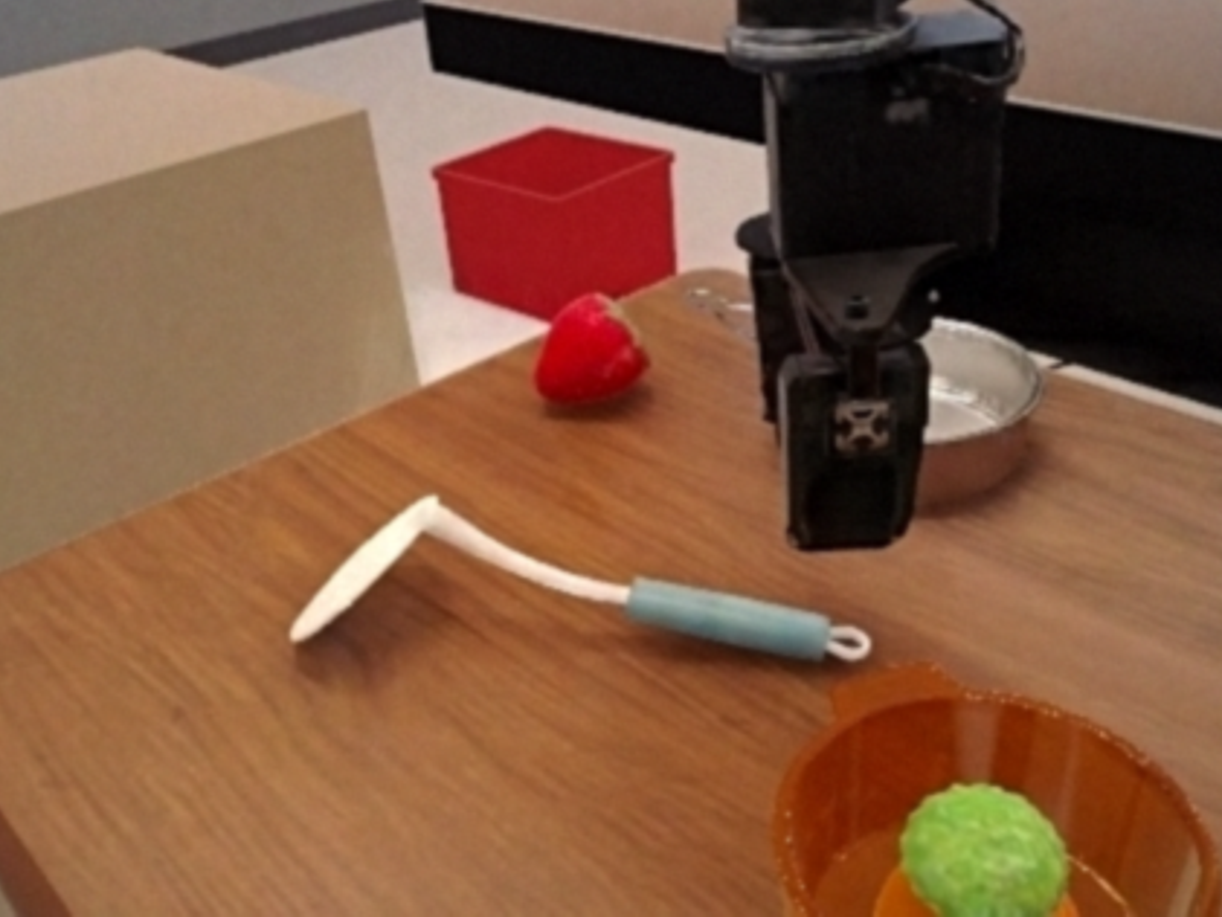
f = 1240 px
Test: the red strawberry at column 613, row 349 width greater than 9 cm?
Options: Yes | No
No

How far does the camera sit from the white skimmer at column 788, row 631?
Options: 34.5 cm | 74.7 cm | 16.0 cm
34.5 cm

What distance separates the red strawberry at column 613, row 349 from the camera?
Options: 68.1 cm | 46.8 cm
46.8 cm

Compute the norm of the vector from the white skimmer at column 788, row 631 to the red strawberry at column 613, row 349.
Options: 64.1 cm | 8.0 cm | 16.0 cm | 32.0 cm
16.0 cm

